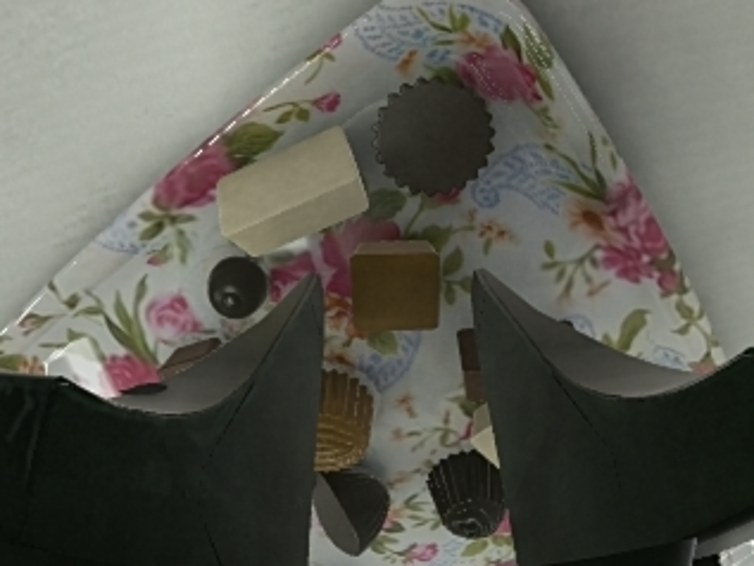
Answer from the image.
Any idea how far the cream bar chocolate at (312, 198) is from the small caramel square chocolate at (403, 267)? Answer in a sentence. Between the cream bar chocolate at (312, 198) and the small caramel square chocolate at (403, 267), the distance is 29 mm.
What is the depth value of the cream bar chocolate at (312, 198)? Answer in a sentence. The cream bar chocolate at (312, 198) sits 133 mm from the camera.
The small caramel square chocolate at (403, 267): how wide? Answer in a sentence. For the small caramel square chocolate at (403, 267), the width is 22 mm.
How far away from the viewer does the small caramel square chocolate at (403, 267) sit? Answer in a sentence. The camera depth at the small caramel square chocolate at (403, 267) is 146 mm.
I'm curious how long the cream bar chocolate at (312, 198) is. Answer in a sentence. The longest measurement of the cream bar chocolate at (312, 198) is around 35 mm.
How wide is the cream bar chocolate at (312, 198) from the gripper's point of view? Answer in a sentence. To grasp the cream bar chocolate at (312, 198), the gripper must open about 22 mm.
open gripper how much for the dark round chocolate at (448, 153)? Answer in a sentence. The breadth of the dark round chocolate at (448, 153) is about 29 mm.
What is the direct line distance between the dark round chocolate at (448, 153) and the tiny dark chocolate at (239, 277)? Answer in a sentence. The 3D distance between the dark round chocolate at (448, 153) and the tiny dark chocolate at (239, 277) comes to 64 mm.
